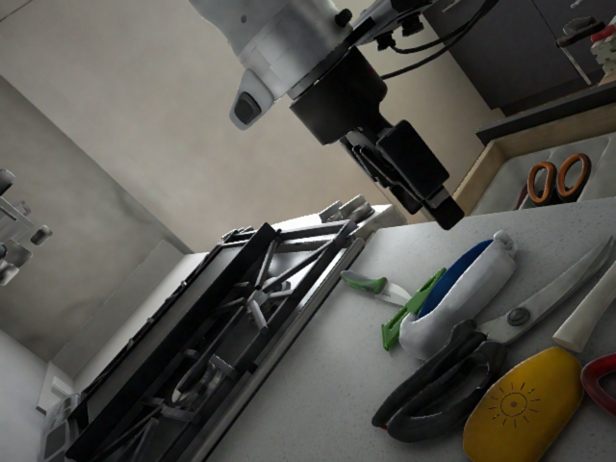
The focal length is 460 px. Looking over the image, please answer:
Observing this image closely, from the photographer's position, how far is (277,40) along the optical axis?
0.34 m

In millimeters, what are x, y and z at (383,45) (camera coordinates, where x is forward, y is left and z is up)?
(415, -69, 169)

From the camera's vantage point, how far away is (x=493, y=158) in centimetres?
82.5

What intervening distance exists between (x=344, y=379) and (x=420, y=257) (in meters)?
0.18

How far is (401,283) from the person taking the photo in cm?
55.8

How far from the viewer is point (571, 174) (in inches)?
29.42

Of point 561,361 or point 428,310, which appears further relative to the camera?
point 428,310

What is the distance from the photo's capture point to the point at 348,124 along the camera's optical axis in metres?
0.37

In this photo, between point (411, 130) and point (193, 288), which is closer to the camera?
point (411, 130)

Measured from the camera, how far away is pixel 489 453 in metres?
0.30

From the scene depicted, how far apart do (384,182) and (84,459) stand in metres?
0.70

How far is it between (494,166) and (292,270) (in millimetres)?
414

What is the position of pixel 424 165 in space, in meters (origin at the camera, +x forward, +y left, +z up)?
(0.345, -0.089, 0.050)

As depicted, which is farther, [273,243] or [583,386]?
[273,243]

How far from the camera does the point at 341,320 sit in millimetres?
597

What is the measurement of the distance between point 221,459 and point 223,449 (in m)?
0.01

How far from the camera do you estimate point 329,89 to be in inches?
14.00
